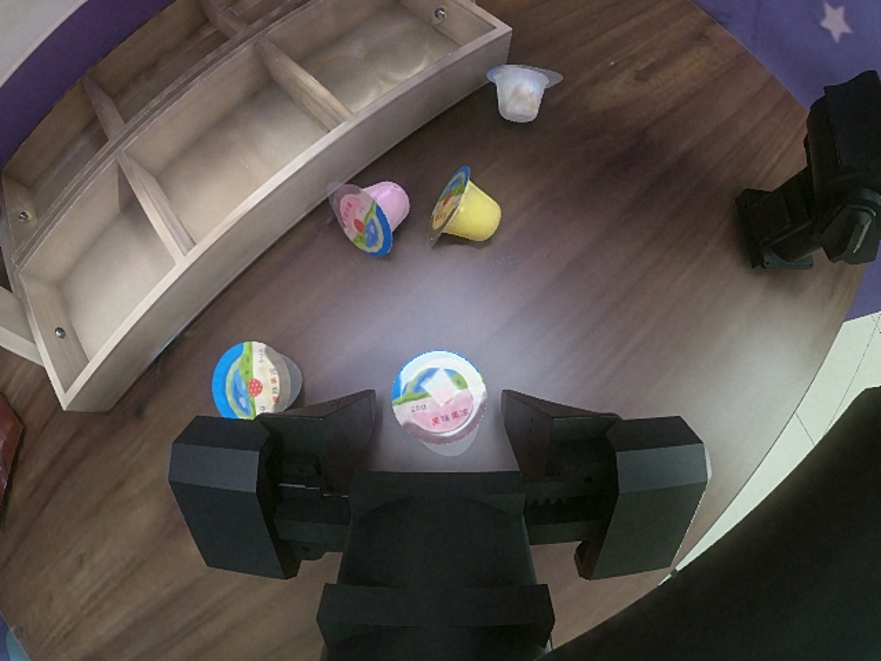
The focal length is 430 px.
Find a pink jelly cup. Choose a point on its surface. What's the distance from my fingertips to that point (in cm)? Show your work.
Where the fingertips would meet: at (438, 396), depth ≈ 21.7 cm
Pink jelly cup: at (432, 402), depth ≈ 22.2 cm
Forward = object depth − fingertip depth = 22.2 − 21.7 = 0.5 cm
Right of the fingertips ≈ -0.3 cm
Down from the fingertips ≈ 0.4 cm
Distance = √(forward² + right² + down²) = √(0.5² + (-0.3)² + 0.4²) = 0.7 cm
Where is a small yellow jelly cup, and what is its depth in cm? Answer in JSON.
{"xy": [479, 215], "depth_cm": 24.4}
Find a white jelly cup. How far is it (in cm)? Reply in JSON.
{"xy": [515, 81], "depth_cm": 25.7}
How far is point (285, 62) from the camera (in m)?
0.243
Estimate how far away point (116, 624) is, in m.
0.222
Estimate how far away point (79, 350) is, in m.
0.249
